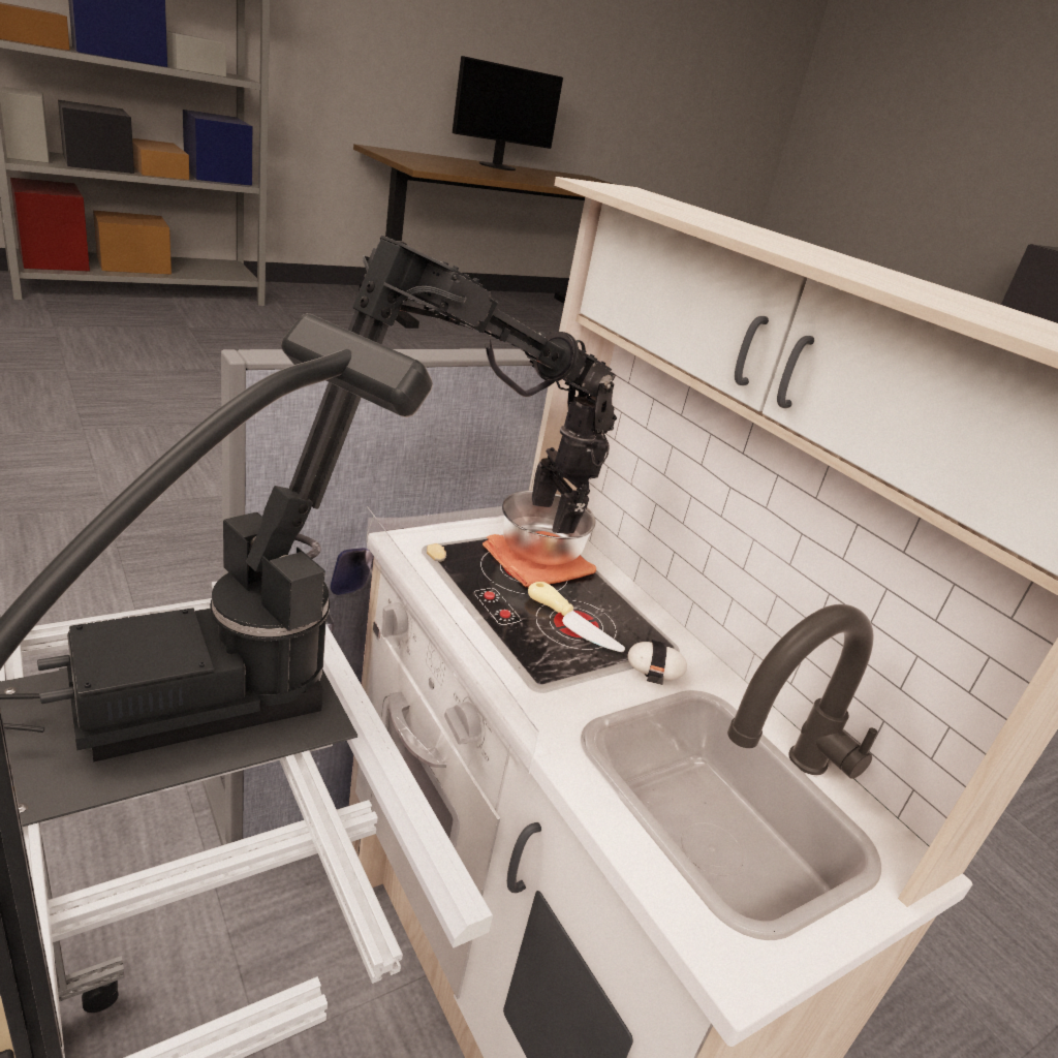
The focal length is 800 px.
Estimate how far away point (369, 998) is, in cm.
113.7
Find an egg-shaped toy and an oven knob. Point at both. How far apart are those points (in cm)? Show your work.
Egg-shaped toy: pixel (653, 666), depth ~ 82.2 cm
Oven knob: pixel (470, 720), depth ~ 80.4 cm
Offset in the image plane ~ 19.2 cm
Depth offset = 82.2 - 80.4 = 1.8 cm
Total distance = sqrt(offset in the image plane**2 + depth offset**2) = sqrt(19.2**2 + 1.8**2) = 19.3 cm
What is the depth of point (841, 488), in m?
0.735
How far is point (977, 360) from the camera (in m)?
0.556
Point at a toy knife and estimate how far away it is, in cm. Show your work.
Position in the image: (587, 628)
Edges: (531, 583), (612, 649)
Size in pixels = sqrt((612 - 531)**2 + (649 - 583)**2) = 104 px
Real size ~ 12.2 cm
Depth = focal length * real size / size in pixels = 800 * 12.2 / 104 = 93.8 cm
